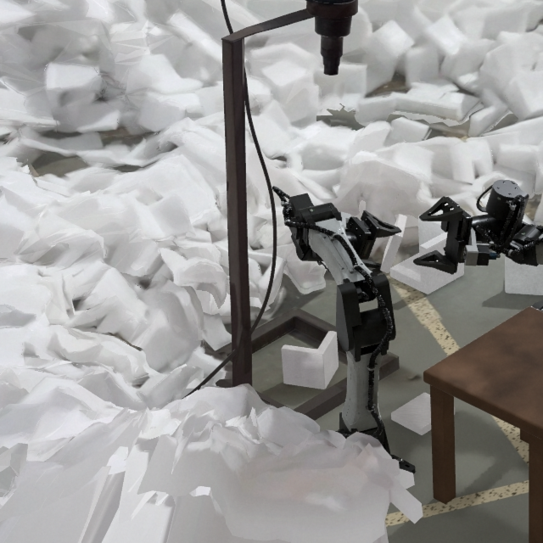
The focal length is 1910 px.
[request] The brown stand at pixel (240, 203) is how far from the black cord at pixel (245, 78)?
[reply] 0.25 metres
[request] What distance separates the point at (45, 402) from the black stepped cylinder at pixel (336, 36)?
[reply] 0.93 metres
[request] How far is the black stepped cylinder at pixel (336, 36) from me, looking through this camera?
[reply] 3.70 metres
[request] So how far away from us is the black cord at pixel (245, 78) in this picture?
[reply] 3.60 metres
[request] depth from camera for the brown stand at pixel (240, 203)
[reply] 3.68 metres
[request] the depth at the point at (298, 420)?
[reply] 3.42 metres
